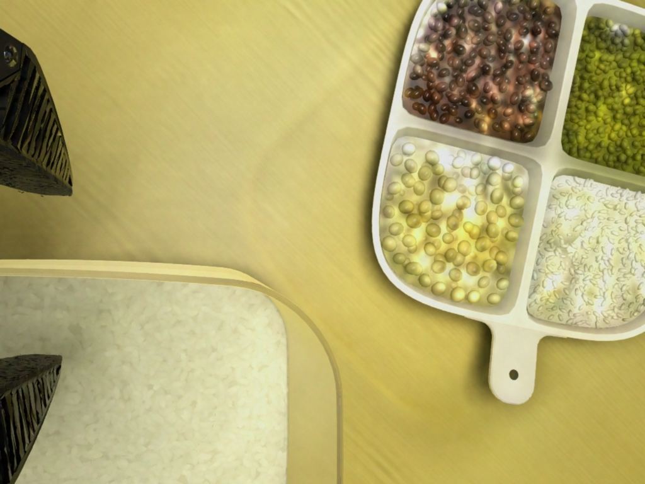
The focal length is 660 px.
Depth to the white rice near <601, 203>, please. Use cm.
approx. 32 centimetres
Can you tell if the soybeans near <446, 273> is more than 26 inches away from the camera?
nope
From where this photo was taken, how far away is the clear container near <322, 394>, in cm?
approx. 21 centimetres
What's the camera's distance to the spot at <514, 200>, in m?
approx. 0.31 metres
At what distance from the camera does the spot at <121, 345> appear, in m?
approx. 0.26 metres
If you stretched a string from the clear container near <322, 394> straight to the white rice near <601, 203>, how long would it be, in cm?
approx. 19 centimetres
